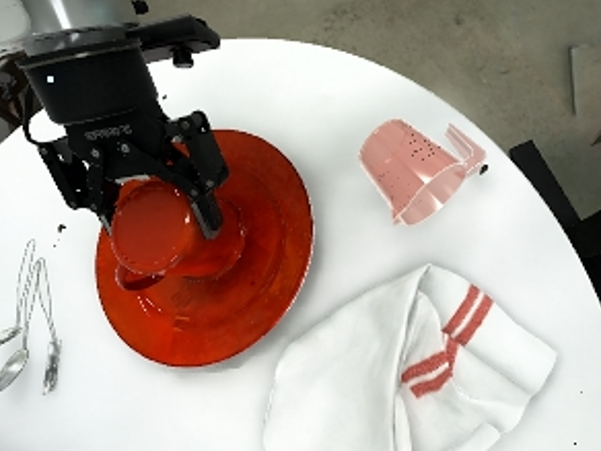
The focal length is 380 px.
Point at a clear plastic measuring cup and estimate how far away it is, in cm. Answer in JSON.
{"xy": [427, 167], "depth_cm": 33.3}
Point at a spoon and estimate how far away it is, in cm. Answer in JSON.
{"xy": [19, 363], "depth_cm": 45.3}
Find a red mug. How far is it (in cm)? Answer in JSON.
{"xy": [145, 217], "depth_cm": 32.2}
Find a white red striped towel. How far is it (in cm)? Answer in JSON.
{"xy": [460, 386], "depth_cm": 32.1}
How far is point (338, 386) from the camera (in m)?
0.364
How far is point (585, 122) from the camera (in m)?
1.121
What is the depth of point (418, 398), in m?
0.351
